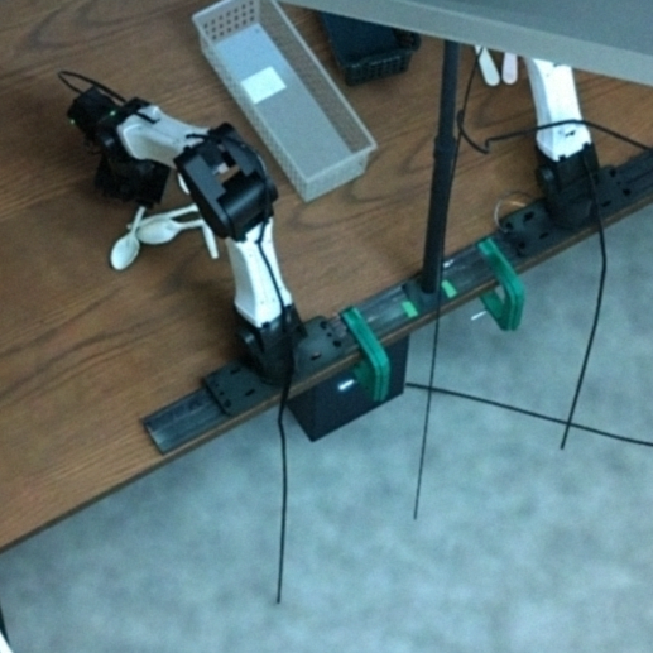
Query: I need to know if the spot at pixel 363,43 is closer than 3 m to the camera.
Result: No.
Query: Could you estimate how far the clear white plastic basket at 246,58 is from the camera? Answer in a sentence.
Result: It's roughly 4.2 m from the lens.
Query: How far away from the viewer does the white spoon at 167,231 sit? Tell me briefly.
Result: Looks like 4.0 m.
Query: Which of the two, the spot at pixel 322,341 or the spot at pixel 475,491, is further from the camera? Tell me briefly.
Result: The spot at pixel 475,491.
Query: how far away is the spot at pixel 190,47 from the camera in this shot
Tell me briefly.
Result: 4.2 m, roughly.
